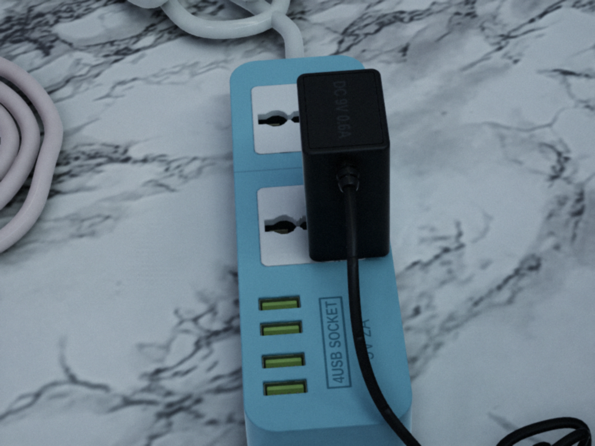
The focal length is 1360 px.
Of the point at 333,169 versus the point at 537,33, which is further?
the point at 537,33

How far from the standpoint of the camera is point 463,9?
21.89 inches

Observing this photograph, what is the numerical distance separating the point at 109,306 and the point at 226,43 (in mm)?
138

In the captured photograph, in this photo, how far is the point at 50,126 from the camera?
50.8 cm

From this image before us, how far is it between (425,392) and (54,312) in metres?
0.13

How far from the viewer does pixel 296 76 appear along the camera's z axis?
48.6 centimetres

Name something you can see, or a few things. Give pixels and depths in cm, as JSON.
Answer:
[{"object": "black plug", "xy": [334, 112], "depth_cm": 40.0}]

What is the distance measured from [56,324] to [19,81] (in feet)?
0.38

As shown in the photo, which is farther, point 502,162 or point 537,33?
point 537,33

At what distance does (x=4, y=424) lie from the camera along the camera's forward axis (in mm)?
429

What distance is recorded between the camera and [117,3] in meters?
0.57

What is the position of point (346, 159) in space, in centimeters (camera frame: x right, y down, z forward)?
(1.4, -1.8, 39.2)

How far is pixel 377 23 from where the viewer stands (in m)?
0.55

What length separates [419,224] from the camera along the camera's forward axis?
0.48 meters

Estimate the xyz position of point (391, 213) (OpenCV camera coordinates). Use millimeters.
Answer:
(33, -3, 482)

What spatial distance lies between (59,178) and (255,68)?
8.3cm

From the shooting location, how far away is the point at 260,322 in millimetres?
413
